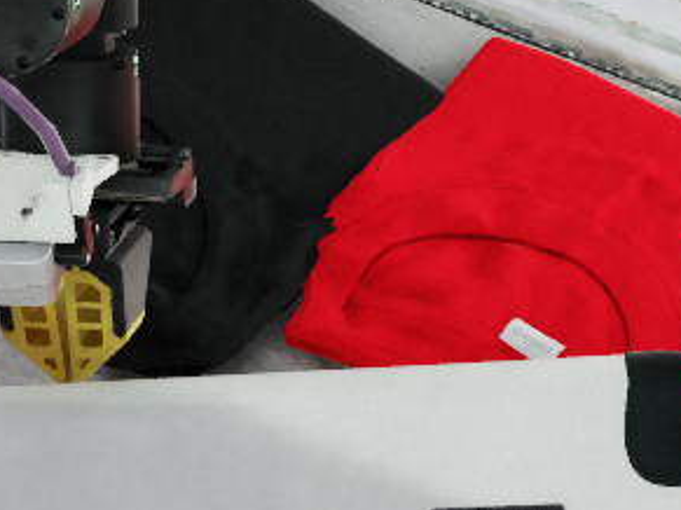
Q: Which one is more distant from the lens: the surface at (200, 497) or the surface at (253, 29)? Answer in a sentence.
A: Comparing the surface at (253, 29) and the surface at (200, 497), the more distant object is the surface at (253, 29).
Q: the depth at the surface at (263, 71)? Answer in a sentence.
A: The camera is separated from the surface at (263, 71) by 1.65 meters.
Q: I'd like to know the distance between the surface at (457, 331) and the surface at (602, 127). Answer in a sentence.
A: Taking depth into account, the surface at (457, 331) and the surface at (602, 127) are 0.13 meters apart.
